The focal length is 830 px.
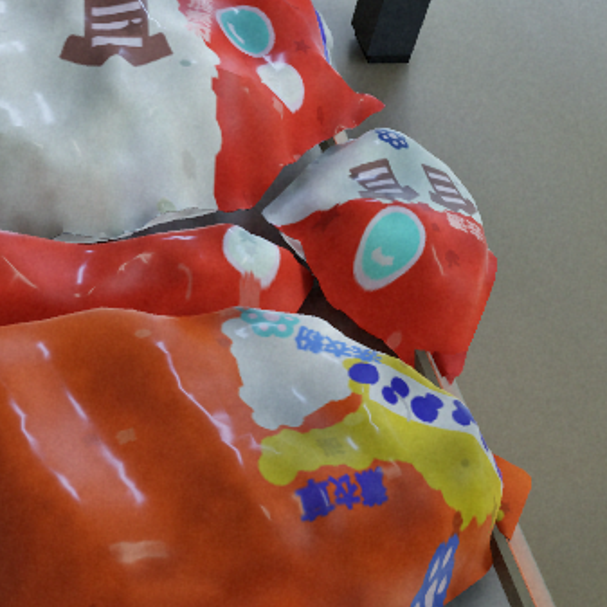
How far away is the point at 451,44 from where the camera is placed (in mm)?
773

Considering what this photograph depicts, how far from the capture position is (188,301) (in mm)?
398

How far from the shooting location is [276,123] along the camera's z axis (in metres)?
0.438

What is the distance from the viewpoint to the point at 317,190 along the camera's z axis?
44.3 centimetres

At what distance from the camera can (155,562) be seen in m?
0.275

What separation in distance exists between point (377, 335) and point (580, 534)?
19.7 cm

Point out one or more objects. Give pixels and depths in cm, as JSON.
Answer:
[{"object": "red white bag", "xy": [94, 56], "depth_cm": 40.3}]

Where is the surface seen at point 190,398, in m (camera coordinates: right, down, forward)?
(-0.037, 0.032, 0.303)

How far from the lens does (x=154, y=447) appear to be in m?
0.295

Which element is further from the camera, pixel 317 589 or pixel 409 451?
pixel 409 451

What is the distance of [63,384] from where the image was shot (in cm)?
31.0

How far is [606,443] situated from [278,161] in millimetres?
294

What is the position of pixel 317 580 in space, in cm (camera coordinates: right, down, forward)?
(0.6, 9.2, 29.3)

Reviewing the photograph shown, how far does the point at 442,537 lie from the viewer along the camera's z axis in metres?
0.323

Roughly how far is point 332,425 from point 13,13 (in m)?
0.257

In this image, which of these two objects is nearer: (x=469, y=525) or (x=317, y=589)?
(x=317, y=589)

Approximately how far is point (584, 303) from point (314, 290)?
258 millimetres
